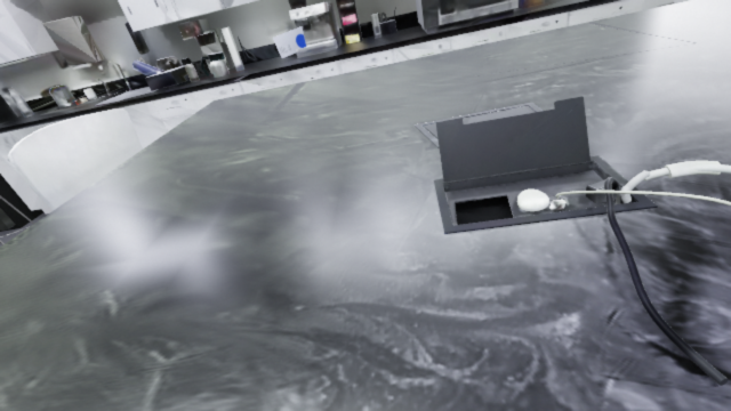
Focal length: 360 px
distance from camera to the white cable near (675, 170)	37.0 centimeters
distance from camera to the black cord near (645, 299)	27.3 centimeters
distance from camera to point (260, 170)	70.1 centimeters
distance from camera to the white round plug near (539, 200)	43.5 centimeters
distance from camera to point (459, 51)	124.5 centimeters
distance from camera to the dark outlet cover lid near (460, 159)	50.8 centimeters
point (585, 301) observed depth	30.4 centimeters
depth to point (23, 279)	53.3 centimeters
